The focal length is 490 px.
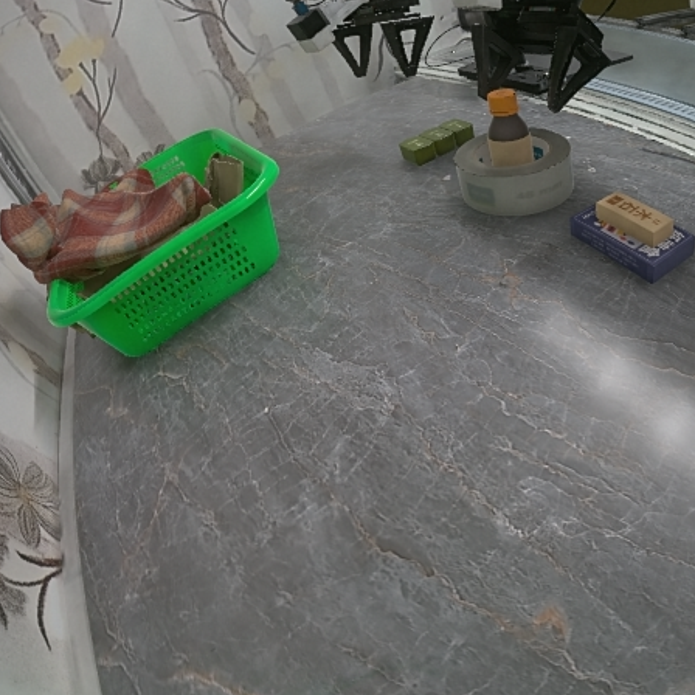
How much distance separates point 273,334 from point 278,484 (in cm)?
15.1

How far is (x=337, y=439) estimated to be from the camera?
321 millimetres

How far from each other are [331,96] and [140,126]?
377 millimetres

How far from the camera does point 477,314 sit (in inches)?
13.96

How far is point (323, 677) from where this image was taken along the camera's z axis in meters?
0.21

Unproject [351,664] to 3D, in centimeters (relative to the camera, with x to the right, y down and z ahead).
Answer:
(-0.1, 16.3, 21.6)

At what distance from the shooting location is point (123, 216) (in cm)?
55.6

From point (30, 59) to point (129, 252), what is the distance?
1.734 ft

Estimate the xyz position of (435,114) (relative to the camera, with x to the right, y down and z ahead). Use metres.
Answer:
(0.124, -0.352, 0.670)

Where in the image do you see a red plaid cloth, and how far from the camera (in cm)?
[118, 230], 50.7 cm

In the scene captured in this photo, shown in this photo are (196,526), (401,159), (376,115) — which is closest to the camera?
(196,526)

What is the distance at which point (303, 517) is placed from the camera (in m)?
0.29

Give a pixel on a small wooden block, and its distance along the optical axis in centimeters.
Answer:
(607, 208), 34.1 centimeters

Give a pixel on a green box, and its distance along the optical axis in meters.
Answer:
[459, 132], 0.547 meters

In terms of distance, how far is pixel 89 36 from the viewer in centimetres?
64.6

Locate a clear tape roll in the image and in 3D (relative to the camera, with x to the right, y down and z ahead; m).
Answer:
(495, 186), at (0.130, -0.146, 0.411)

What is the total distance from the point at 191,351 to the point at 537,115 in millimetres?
523

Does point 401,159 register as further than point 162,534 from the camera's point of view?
Yes

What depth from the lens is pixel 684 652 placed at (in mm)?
157

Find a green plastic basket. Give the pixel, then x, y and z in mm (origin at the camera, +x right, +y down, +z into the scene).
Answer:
(96, 320), at (-235, -28, 419)

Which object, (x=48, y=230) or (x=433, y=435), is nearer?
(x=433, y=435)

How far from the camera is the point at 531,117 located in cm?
57.6
